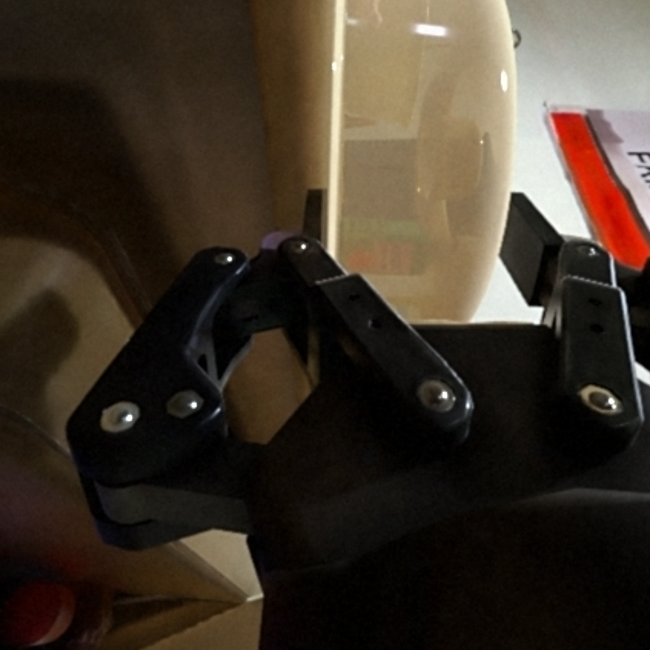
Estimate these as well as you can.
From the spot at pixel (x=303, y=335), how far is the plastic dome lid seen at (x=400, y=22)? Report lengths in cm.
8.8
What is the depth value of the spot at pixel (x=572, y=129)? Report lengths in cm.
139.7
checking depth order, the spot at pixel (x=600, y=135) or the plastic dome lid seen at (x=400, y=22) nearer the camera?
plastic dome lid seen at (x=400, y=22)
